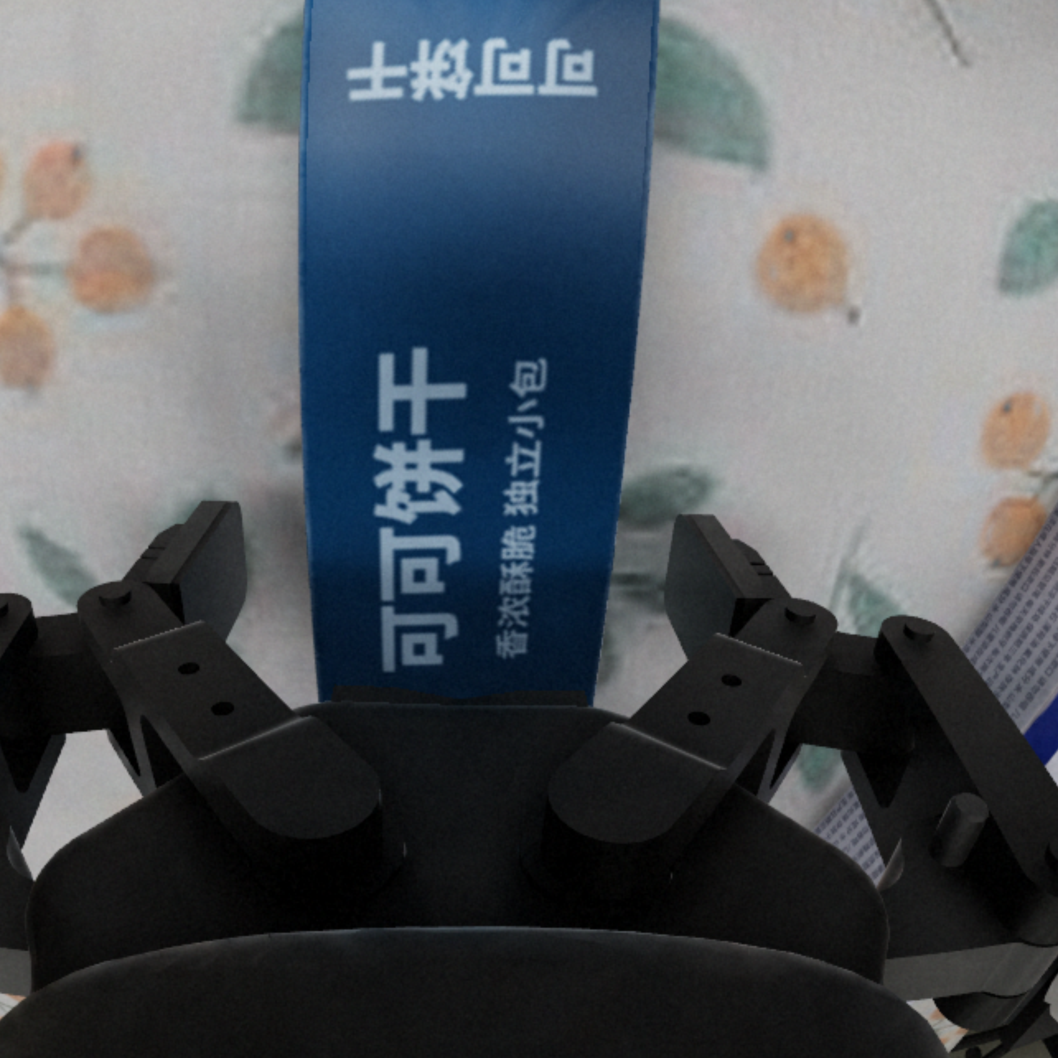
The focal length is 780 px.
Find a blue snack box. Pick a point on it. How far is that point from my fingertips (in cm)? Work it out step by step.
Where the fingertips would meet: at (457, 540), depth ~ 15.8 cm
Blue snack box: at (462, 592), depth ~ 12.8 cm
Forward = object depth - fingertip depth = 12.8 - 15.8 = -3.0 cm
Right of the fingertips ~ 0.2 cm
Down from the fingertips ~ 0.7 cm
Straight-line distance = sqrt(forward**2 + right**2 + down**2) = sqrt((-3.0)**2 + 0.2**2 + 0.7**2) = 3.1 cm
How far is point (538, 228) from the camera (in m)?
0.107
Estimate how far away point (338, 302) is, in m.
0.110
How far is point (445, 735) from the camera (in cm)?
8.4
